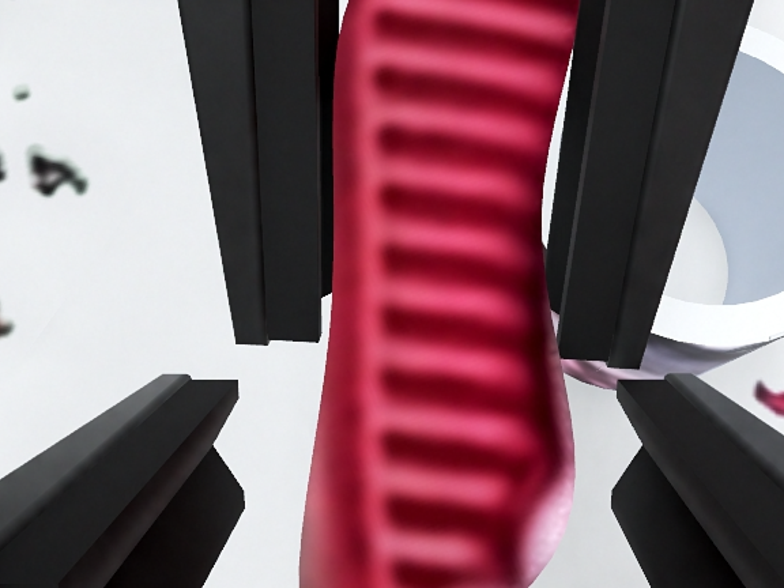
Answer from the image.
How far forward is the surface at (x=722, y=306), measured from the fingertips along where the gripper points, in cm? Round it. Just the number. 6
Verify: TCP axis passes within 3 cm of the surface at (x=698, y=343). no
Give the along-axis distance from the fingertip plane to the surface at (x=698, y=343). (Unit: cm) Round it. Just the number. 6
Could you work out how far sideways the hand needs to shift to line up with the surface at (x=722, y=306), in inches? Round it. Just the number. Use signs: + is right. 3
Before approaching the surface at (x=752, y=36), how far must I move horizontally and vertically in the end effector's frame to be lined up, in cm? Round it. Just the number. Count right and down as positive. 9, -8
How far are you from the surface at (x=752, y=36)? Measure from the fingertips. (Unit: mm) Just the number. 153
